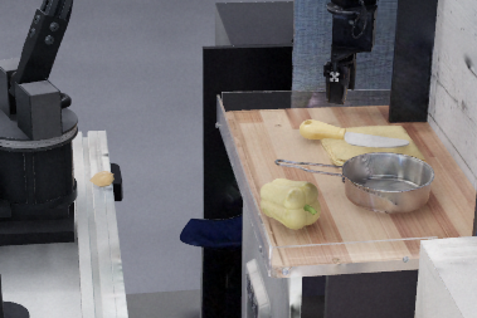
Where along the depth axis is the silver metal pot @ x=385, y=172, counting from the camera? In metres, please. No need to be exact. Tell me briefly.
1.4m, roughly.
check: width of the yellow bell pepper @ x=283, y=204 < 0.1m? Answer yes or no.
Yes
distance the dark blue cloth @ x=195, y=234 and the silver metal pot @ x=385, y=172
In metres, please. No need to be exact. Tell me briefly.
That's roughly 0.5m.
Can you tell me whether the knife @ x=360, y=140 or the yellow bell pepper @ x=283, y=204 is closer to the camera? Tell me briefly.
I'd say the yellow bell pepper.
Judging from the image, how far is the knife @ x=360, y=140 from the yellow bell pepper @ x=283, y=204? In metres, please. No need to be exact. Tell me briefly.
Looks like 0.2m.
